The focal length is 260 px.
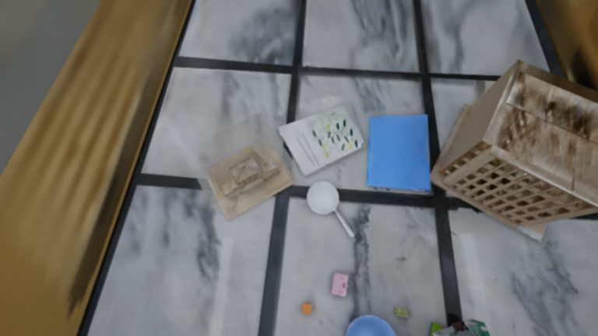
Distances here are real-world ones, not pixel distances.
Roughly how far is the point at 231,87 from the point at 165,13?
0.676 metres

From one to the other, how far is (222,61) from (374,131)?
0.767 metres

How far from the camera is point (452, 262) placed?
87.1 cm

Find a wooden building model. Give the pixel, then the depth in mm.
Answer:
[529, 119], 761 mm

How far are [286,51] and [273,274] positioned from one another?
97.6 cm

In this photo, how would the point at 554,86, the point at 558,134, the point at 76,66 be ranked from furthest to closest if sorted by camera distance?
the point at 76,66, the point at 554,86, the point at 558,134

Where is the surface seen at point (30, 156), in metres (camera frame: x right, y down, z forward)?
(-1.118, -0.047, 1.086)

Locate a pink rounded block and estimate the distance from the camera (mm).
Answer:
(336, 286), 827 mm

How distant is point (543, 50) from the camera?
3.977 feet

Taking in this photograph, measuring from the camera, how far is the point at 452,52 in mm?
1215

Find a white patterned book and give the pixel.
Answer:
[308,144]

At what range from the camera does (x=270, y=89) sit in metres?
1.147

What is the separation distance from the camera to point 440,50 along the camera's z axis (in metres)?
1.221

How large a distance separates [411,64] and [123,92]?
1.330 m

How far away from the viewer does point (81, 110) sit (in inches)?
46.03

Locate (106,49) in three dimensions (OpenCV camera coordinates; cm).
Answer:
(-96.6, -59.5, 130.7)

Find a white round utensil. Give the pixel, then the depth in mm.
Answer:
[320,201], 951 mm

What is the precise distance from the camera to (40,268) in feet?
3.016

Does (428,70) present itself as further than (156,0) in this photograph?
No

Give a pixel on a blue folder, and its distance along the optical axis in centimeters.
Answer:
(394, 148), 101.7 centimeters

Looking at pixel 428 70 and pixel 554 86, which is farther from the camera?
pixel 428 70

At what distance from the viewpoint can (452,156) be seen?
0.927 m
